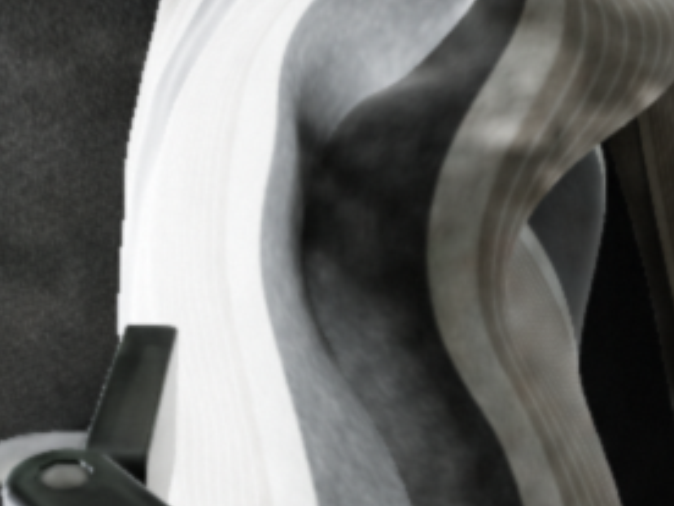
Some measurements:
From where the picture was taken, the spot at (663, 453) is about 66.5 cm away.
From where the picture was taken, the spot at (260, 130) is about 16.0 cm away.
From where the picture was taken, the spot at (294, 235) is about 16.2 cm away.
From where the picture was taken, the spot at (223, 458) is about 22.0 cm away.
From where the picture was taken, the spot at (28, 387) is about 52.2 cm away.
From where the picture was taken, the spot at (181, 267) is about 20.2 cm away.
